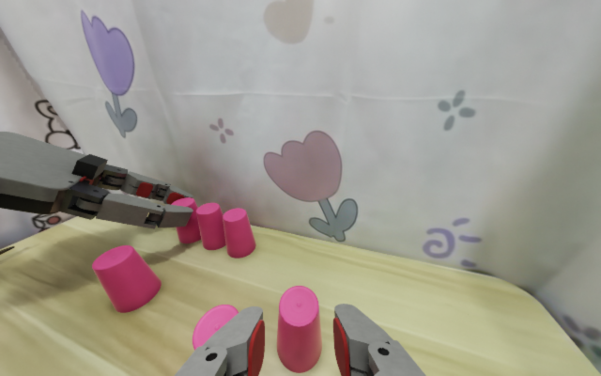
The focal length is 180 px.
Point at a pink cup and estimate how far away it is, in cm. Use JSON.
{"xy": [301, 327], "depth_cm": 17.4}
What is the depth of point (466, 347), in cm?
22.7
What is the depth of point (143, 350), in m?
0.226
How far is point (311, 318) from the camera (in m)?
0.181
